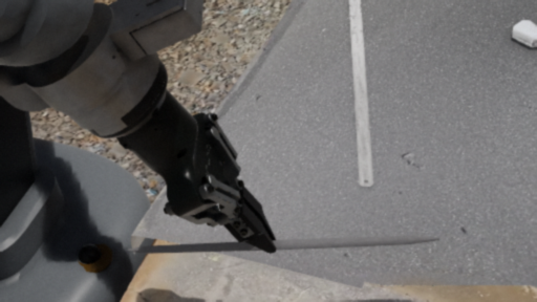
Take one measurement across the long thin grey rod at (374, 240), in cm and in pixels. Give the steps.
Actual span ≈ 13.1 cm
Edges: (274, 244), (439, 239)
Span in pixels = √((439 − 274)² + (244 − 239)²) = 165 px
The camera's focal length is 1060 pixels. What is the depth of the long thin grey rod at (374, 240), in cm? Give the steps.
Distance = focal length × actual span ÷ span in pixels = 1060 × 13.1 ÷ 165 = 84.2 cm
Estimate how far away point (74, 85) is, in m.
0.684
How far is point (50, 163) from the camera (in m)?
2.046
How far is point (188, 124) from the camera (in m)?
0.757
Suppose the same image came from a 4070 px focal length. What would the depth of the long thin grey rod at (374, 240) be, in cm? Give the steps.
Distance = focal length × actual span ÷ span in pixels = 4070 × 13.1 ÷ 165 = 323.1 cm
